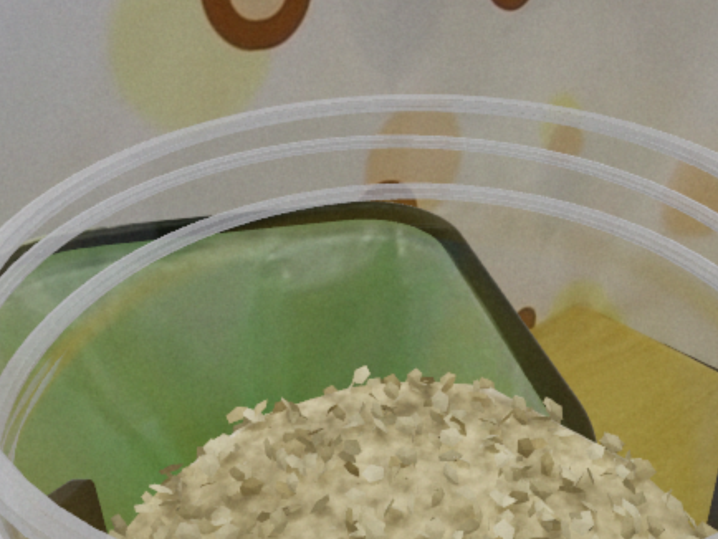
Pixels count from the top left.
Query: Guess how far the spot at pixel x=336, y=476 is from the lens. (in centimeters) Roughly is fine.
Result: Estimated at 11 cm.
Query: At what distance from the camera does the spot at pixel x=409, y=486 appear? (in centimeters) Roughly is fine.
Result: About 11 cm from the camera.
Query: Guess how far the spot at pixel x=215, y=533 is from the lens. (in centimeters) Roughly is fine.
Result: That's 10 cm.
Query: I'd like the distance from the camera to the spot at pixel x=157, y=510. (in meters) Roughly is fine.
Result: Depth: 0.11 m.
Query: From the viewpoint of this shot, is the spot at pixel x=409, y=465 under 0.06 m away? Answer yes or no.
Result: no
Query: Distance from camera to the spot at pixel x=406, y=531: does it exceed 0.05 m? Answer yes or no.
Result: yes
